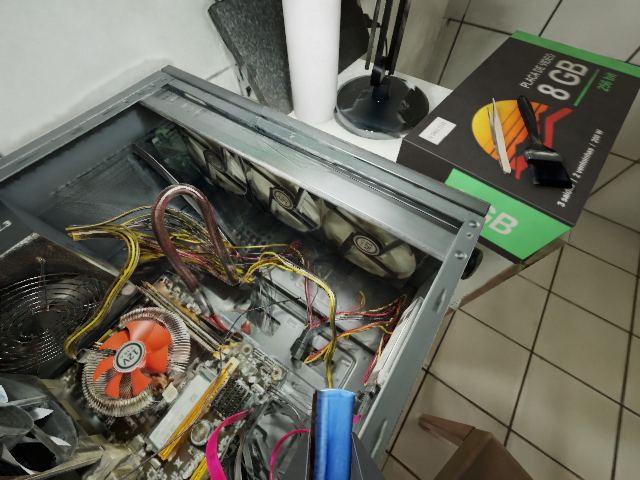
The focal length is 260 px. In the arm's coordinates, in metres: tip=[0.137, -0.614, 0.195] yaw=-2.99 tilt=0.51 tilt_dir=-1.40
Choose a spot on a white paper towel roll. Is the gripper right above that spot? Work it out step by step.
White paper towel roll: pixel (321, 51)
Where the gripper would land: (325, 403)
Error right in the image ≈ -0.002 m
Error up in the image ≈ 0.381 m
Image right, in the arm's axes = (cos(yaw), sin(yaw)) = (cos(-2.99), sin(-2.99)) = (-0.989, -0.151)
Image up, in the arm's axes = (-sin(yaw), cos(yaw)) = (0.151, -0.989)
Move = error right × image right + error up × image up = -0.002 × (-0.989, -0.151) + 0.381 × (0.151, -0.989) = (0.060, -0.377) m
Target = tip + move = (0.137, -0.614) + (0.060, -0.377) = (0.197, -0.991) m
Distance to move = √(0.060² + (-0.377)²) = 0.382 m
Lined up (within 0.02 m)? 0.382 ≥ 0.02, so no
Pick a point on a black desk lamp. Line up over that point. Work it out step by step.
Black desk lamp: pixel (356, 108)
Where the gripper would land: (325, 403)
Error right in the image ≈ 0.053 m
Error up in the image ≈ 0.391 m
Image right, in the arm's axes = (cos(yaw), sin(yaw)) = (cos(-2.99), sin(-2.99)) = (-0.989, -0.151)
Image up, in the arm's axes = (-sin(yaw), cos(yaw)) = (0.151, -0.989)
Move = error right × image right + error up × image up = 0.053 × (-0.989, -0.151) + 0.391 × (0.151, -0.989) = (0.007, -0.395) m
Target = tip + move = (0.137, -0.614) + (0.007, -0.395) = (0.144, -1.009) m
Distance to move = √(0.007² + (-0.395)²) = 0.395 m
Lined up to begin with (within 0.02 m)? 0.395 ≥ 0.02, so no
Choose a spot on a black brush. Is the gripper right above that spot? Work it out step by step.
Black brush: pixel (543, 167)
Where the gripper would land: (325, 403)
Error right in the image ≈ 0.207 m
Error up in the image ≈ 0.194 m
Image right, in the arm's axes = (cos(yaw), sin(yaw)) = (cos(-2.99), sin(-2.99)) = (-0.989, -0.151)
Image up, in the arm's axes = (-sin(yaw), cos(yaw)) = (0.151, -0.989)
Move = error right × image right + error up × image up = 0.207 × (-0.989, -0.151) + 0.194 × (0.151, -0.989) = (-0.175, -0.223) m
Target = tip + move = (0.137, -0.614) + (-0.175, -0.223) = (-0.038, -0.837) m
Distance to move = √((-0.175)² + (-0.223)²) = 0.283 m
Lined up (within 0.02 m)? 0.283 ≥ 0.02, so no
